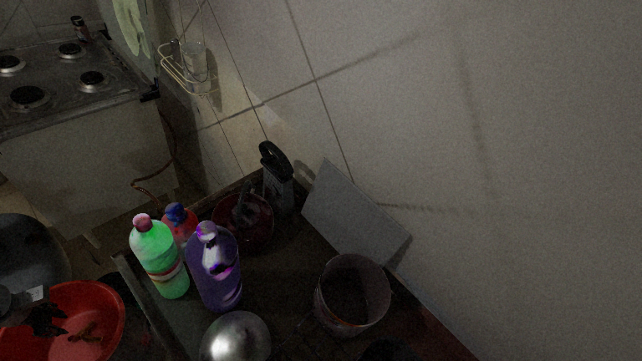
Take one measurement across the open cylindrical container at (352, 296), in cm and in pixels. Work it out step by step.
True size ≈ 17.6 cm
Endpoints: (324, 266), (375, 322)
Size in pixels = √((375 − 324)² + (322 − 266)²) = 76 px
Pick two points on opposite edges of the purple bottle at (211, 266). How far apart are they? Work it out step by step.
True size ≈ 10.1 cm
Endpoints: (188, 269), (239, 263)
Size in pixels = √((239 − 188)² + (269 − 263)²) = 51 px
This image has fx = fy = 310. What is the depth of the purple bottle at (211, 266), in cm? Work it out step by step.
Distance from the camera = focal length × true size / size in pixels = 310 × 10.1 / 51 = 61.4 cm
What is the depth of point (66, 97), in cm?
114.7
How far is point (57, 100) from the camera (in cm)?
112.9
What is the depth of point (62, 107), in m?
1.114
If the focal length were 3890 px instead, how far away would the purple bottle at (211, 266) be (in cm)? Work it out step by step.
Distance from the camera = focal length × true size / size in pixels = 3890 × 10.1 / 51 = 770.4 cm
